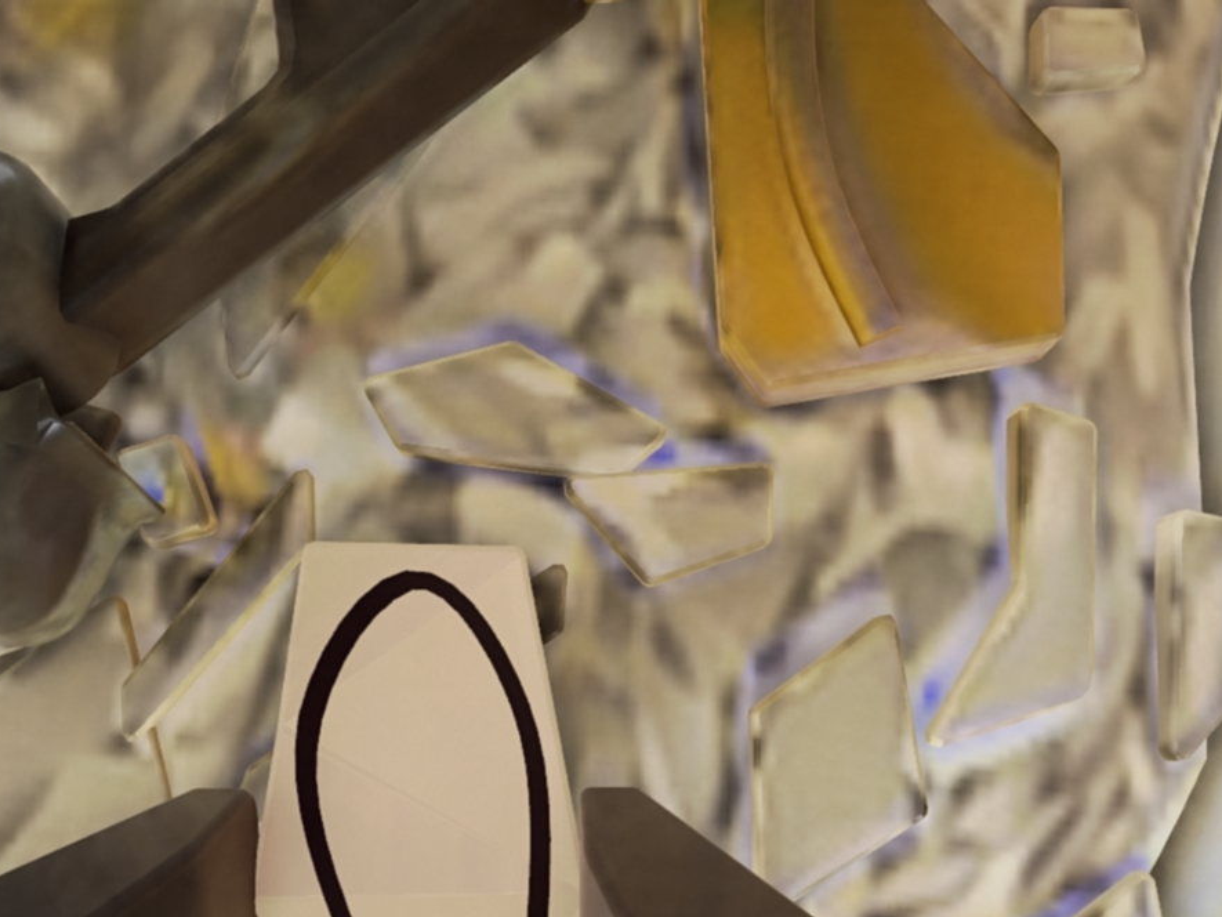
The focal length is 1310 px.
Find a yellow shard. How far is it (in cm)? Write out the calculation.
Location: (822, 224)
Edge pixels: (710, 205), (1061, 184)
Size in the image = √((1061 - 710)² + (205 - 184)²) = 352 px
True size ≈ 2.7 cm
Distance from the camera = focal length × true size / size in the image = 1310 × 2.7 / 352 = 10.0 cm
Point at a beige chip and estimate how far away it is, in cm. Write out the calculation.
Location: (823, 793)
Edge pixels: (750, 773), (916, 745)
Size in the image = √((916 - 750)² + (773 - 745)²) = 168 px
True size ≈ 1.3 cm
Distance from the camera = focal length × true size / size in the image = 1310 × 1.3 / 168 = 10.1 cm
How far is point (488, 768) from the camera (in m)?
0.093
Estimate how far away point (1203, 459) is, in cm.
10.7
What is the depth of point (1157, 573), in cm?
9.9
